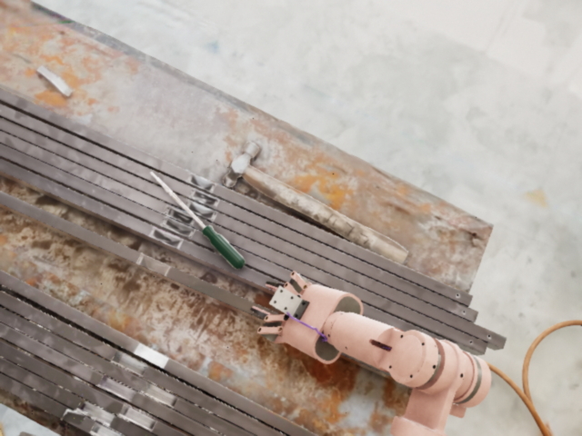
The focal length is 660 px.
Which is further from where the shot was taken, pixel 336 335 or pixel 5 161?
pixel 5 161

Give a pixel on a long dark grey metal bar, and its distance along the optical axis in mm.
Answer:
[66,228], 1015 mm

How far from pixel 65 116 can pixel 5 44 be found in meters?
0.172

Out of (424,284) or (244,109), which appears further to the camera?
(244,109)

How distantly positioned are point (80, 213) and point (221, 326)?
290 millimetres

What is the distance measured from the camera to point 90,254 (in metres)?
1.048

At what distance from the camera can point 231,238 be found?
1032mm

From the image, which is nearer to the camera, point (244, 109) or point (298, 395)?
point (298, 395)

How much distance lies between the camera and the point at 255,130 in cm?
112.2

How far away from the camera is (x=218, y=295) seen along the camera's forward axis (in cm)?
100.4

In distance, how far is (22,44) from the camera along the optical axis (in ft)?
3.725

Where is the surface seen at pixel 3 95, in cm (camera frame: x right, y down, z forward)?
(-46.2, -19.7, 106.8)

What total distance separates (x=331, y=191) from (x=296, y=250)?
0.431 feet

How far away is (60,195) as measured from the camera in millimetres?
1031

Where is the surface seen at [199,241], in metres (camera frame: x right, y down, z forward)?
(-0.141, 0.036, 1.027)

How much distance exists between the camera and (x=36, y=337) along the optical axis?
97.3cm

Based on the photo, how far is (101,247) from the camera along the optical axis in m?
1.011

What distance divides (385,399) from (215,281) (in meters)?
0.320
